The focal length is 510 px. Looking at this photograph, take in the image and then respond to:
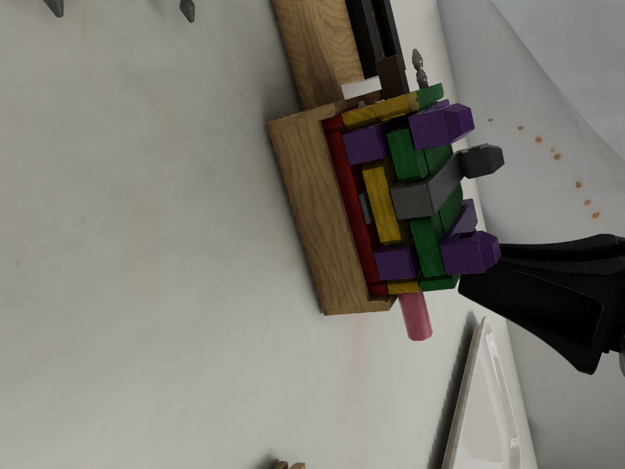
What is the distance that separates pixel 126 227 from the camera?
0.153 metres

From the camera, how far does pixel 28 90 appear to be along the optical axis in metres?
0.132

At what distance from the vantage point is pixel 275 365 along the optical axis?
210mm

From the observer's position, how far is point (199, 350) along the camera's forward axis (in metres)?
0.172

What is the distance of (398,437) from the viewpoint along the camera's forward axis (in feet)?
1.019

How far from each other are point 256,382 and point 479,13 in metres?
0.537

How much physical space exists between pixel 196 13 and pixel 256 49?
40 mm

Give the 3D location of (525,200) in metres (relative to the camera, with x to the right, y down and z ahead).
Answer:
(0.262, -0.042, 0.627)

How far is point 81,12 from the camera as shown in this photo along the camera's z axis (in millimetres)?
150

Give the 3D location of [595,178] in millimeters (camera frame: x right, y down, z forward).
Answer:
(322, -64, 579)

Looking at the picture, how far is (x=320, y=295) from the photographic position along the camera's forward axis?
0.804 feet

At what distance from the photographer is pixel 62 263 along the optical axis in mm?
133

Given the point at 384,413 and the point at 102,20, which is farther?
the point at 384,413

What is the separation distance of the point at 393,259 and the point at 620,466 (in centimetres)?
70.0

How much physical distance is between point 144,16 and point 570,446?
0.784 m

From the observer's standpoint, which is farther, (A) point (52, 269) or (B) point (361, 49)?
(B) point (361, 49)

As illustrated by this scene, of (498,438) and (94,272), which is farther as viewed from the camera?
(498,438)
